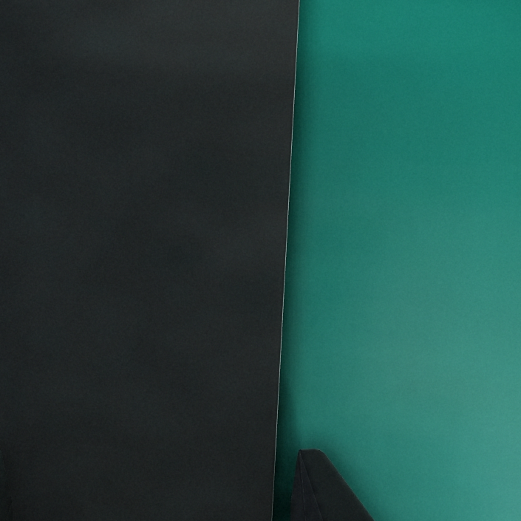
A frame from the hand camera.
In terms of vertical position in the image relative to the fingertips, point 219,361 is further up.
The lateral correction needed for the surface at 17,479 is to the left.
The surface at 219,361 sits 19 mm from the gripper's fingertips.
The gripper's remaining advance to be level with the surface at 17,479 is 6 mm.
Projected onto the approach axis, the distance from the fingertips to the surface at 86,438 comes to 8 mm.
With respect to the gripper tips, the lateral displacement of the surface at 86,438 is 10 mm left.
